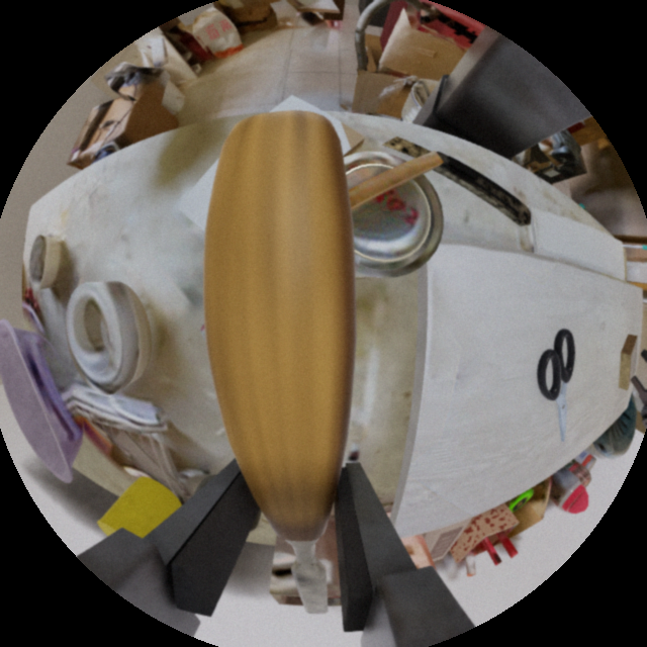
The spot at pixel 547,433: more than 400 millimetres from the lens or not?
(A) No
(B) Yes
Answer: A
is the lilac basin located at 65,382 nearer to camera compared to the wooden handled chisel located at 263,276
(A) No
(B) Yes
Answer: A
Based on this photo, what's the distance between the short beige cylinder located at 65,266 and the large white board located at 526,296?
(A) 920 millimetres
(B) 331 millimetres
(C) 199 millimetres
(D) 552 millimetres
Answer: D
